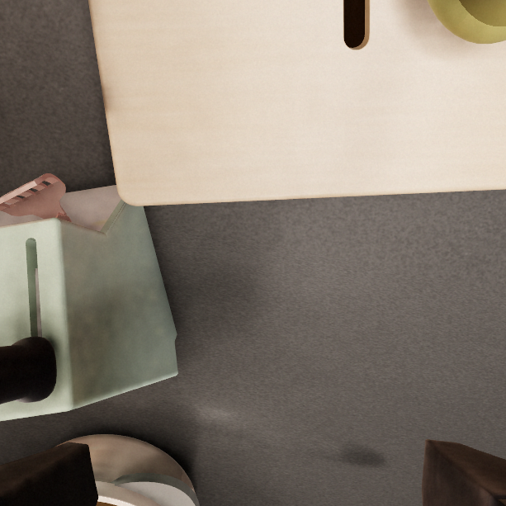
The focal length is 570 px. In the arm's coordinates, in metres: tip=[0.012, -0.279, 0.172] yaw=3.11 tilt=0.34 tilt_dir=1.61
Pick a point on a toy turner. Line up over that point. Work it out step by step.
Toy turner: at (44, 201)
Where the gripper would land: (267, 184)
Offset right in the image ≈ -0.084 m
Offset up in the image ≈ 0.017 m (measured parallel to the ground, though from here the point appears below the landing spot)
Image right, in the arm's axes = (cos(yaw), sin(yaw)) = (cos(3.11), sin(3.11)) = (-1.000, 0.032)
Image up, in the arm's axes = (-sin(yaw), cos(yaw)) = (-0.032, -1.000)
Move = offset right × image right + offset up × image up = -0.084 × (-1.000, 0.032) + 0.017 × (-0.032, -1.000) = (0.083, -0.020) m
Target = tip + move = (0.012, -0.279) + (0.083, -0.020) = (0.095, -0.299) m
Length of the move = √(0.083² + (-0.020)²) = 0.085 m
Lined up to begin with (within 0.02 m)? 0.085 ≥ 0.02, so no
